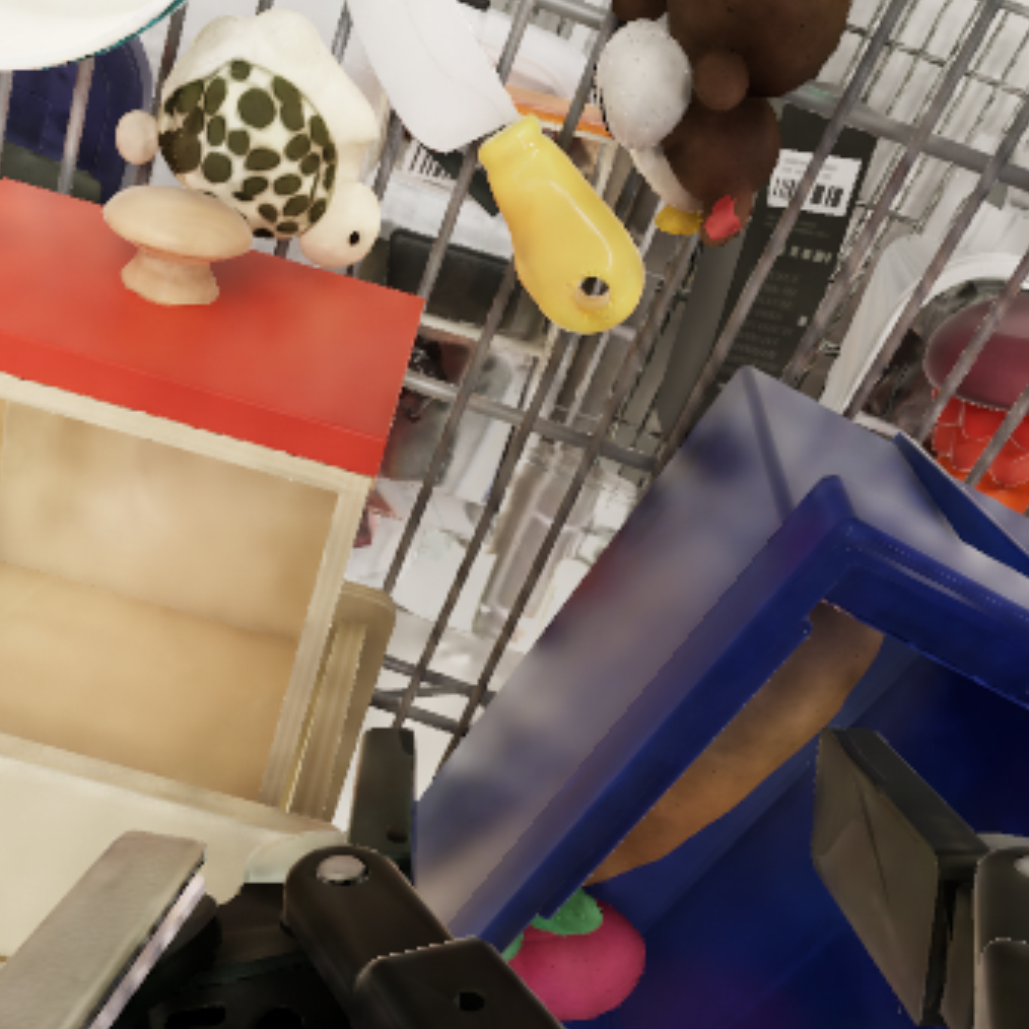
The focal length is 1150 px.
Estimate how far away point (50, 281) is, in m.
0.250
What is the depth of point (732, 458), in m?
0.267
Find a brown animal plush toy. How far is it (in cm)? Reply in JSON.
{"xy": [765, 10], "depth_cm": 22.4}
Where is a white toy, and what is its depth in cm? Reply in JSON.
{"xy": [248, 105], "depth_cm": 26.3}
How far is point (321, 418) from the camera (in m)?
0.227
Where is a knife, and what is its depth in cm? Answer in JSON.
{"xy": [567, 235], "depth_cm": 28.1}
